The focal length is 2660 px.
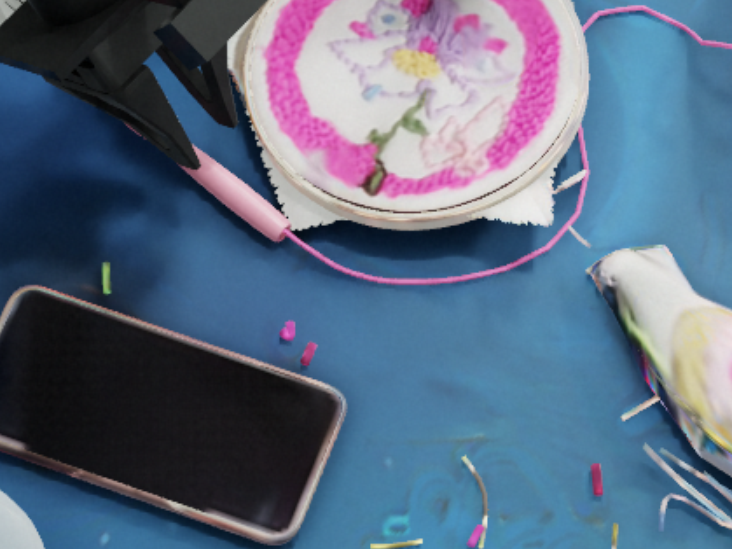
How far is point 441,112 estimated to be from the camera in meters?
1.24

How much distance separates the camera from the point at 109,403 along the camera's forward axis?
1191 millimetres

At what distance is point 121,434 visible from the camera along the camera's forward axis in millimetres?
1185

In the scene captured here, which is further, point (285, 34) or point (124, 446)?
point (285, 34)

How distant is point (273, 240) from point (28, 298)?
0.12m

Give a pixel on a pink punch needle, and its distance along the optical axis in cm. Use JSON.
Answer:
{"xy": [257, 214], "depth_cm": 122.7}

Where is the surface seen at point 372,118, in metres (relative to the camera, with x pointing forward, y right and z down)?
(1.241, 0.003, -0.073)

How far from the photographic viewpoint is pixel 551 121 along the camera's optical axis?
48.36 inches

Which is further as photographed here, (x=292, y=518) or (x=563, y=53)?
(x=563, y=53)

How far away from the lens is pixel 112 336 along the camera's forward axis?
1205 mm

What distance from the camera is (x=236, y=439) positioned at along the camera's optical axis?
1185mm

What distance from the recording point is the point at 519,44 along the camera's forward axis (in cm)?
125.4

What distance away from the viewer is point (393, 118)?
1240mm

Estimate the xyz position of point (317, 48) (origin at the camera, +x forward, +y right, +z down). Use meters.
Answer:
(1.262, -0.023, -0.108)

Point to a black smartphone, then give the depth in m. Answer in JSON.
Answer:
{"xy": [250, 446], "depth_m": 1.184}

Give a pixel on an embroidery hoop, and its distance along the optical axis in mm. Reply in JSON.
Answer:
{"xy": [381, 23], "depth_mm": 1266}

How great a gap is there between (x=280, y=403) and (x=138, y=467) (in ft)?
0.23

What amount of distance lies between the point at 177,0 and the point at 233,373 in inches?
7.61

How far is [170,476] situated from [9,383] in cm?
8.5
